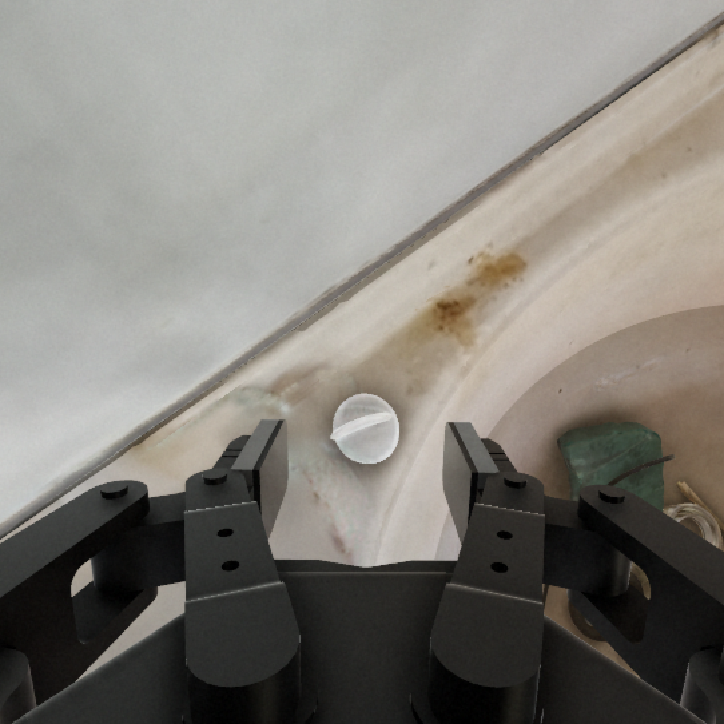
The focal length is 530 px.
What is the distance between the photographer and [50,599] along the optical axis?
8.4 cm

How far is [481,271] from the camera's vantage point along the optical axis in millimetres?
214

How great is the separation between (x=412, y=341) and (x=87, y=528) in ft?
0.457

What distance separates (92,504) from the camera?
10.1 centimetres

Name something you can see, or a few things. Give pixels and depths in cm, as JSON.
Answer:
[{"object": "small white plug", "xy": [359, 425], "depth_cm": 18.0}]

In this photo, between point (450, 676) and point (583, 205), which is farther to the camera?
point (583, 205)

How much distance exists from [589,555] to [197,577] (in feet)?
0.247

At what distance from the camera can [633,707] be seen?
0.191ft

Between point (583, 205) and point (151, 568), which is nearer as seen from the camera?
point (151, 568)

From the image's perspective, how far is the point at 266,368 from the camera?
7.37 inches

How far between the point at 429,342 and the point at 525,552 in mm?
136

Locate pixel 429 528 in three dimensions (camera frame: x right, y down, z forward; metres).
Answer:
(0.038, 0.092, 0.289)

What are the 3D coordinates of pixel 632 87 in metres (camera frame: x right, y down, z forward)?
(0.106, -0.108, 0.206)

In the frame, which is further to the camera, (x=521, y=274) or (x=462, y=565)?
(x=521, y=274)

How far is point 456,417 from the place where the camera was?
0.260 metres

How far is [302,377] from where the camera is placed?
0.199m

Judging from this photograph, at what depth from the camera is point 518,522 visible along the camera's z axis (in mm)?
86

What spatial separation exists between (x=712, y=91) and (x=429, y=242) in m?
0.151
